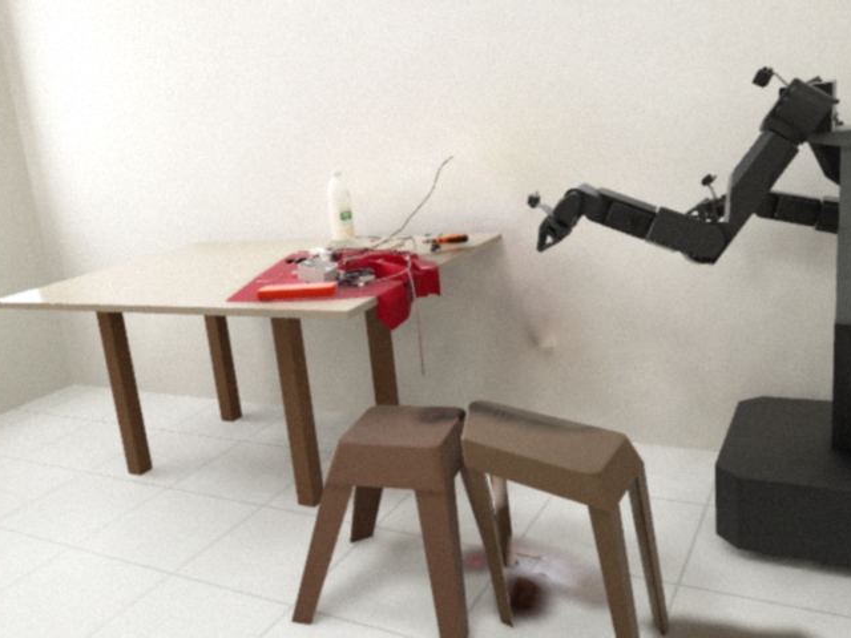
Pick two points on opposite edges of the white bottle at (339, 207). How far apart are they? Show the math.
Actual size: about 26.3 cm
Opposite edges: (336, 175), (344, 244)
Size in pixels = sqrt((344 - 336)^2 + (244 - 175)^2) = 69 px
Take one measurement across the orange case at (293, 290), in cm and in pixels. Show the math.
Actual size: about 23.8 cm
Opposite edges: (256, 293), (339, 288)
Size in pixels = sqrt((339 - 256)^2 + (293 - 288)^2) = 83 px
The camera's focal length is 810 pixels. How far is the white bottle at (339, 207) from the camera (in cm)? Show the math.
Distance = focal length * actual size / size in pixels = 810 * 26.3 / 69 = 308.7 cm
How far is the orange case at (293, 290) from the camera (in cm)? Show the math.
Distance = focal length * actual size / size in pixels = 810 * 23.8 / 83 = 232.3 cm
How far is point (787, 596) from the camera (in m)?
1.98
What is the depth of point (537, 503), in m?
2.58
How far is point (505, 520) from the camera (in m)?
2.25
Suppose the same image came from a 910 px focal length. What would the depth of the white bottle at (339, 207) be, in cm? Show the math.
Distance = focal length * actual size / size in pixels = 910 * 26.3 / 69 = 346.9 cm
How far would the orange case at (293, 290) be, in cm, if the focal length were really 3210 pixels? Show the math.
Distance = focal length * actual size / size in pixels = 3210 * 23.8 / 83 = 920.5 cm
